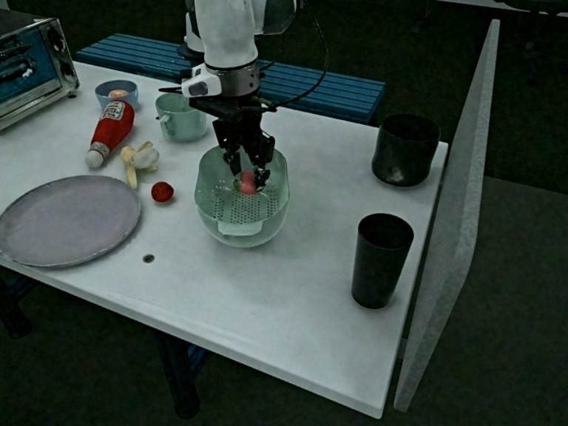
### In this picture, how far from the camera is the pink plate at x=107, y=206? Round it.
about 91 centimetres

### What distance separates the big black cup at x=394, y=166 from the pinkish red berry at x=243, y=183? Round it.
about 33 centimetres

### Give me the direct distance from the pink plate at x=107, y=206 to the red ketchup bottle at x=112, y=115. Round it.
about 28 centimetres

### distance from camera to the big black cup at x=394, y=166? Round it.
about 95 centimetres

### As seen in the photo, which lies farther from the camera: the tall black container at x=373, y=278 or the red ketchup bottle at x=112, y=115?
the red ketchup bottle

### distance from camera to the spot at pixel x=268, y=227? Round it.
about 76 centimetres

### Depth check: which is nearer the camera, the spot at pixel x=123, y=203 or the spot at pixel x=489, y=43?
the spot at pixel x=489, y=43

### Please determine how far apart the spot at pixel x=497, y=21 and the tall black container at x=373, y=278 are. Round it.
about 61 centimetres

